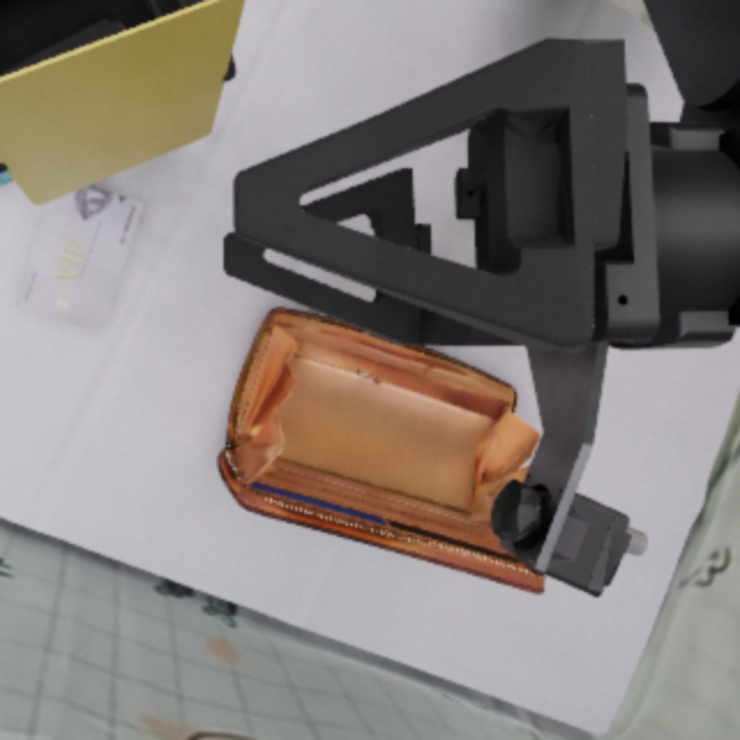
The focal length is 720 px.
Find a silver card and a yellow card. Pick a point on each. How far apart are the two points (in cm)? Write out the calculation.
Silver card: pixel (74, 254), depth: about 45.0 cm
Yellow card: pixel (28, 121), depth: about 14.1 cm
Gap in the image plane: about 7.9 cm
Depth gap = 45.0 - 14.1 = 30.9 cm
Distance = sqrt(gap in the image plane^2 + depth gap^2) = sqrt(7.9^2 + 30.9^2) = 31.9 cm
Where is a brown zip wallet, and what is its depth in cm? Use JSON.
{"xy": [429, 436], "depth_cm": 49.1}
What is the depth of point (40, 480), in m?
0.46
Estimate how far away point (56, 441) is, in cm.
45.6
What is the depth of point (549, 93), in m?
0.15
